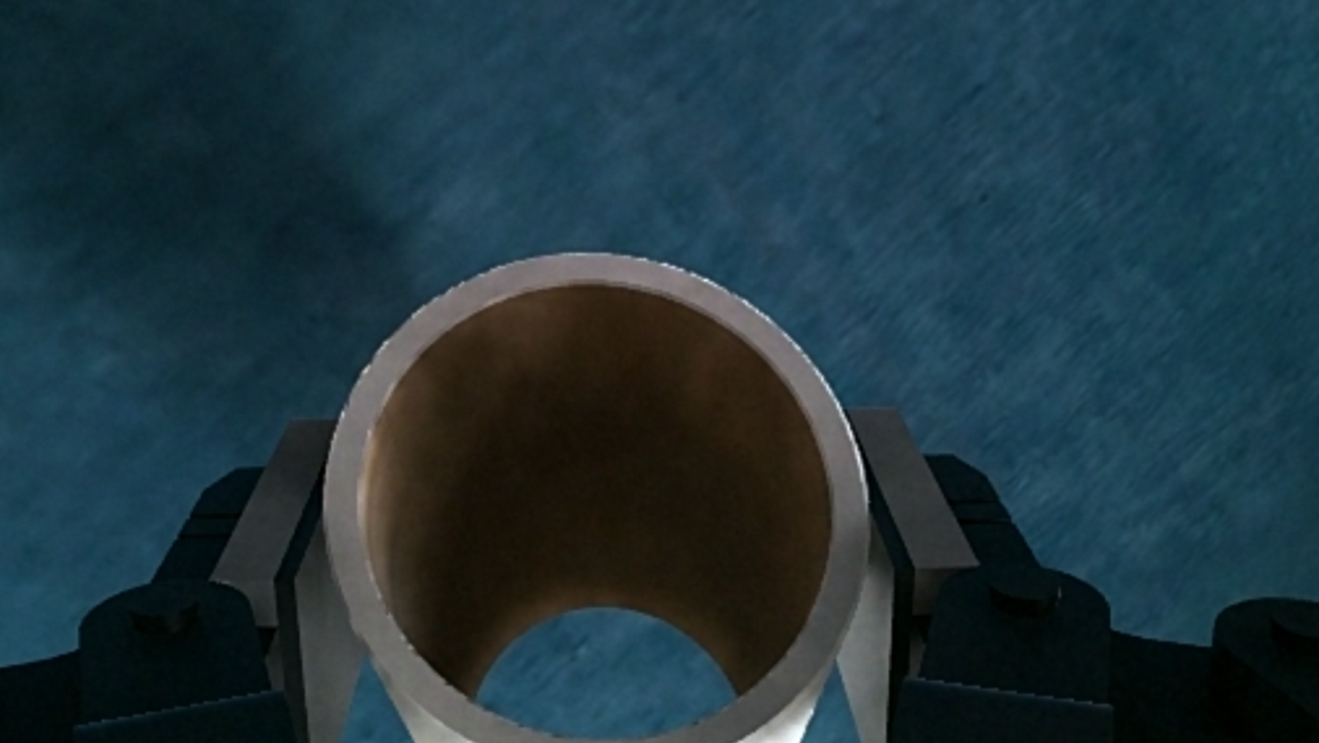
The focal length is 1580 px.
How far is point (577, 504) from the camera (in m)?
0.191
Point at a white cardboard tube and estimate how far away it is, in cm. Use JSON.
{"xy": [634, 452], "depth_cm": 17.5}
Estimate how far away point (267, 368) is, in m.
0.265
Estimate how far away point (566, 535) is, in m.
0.200
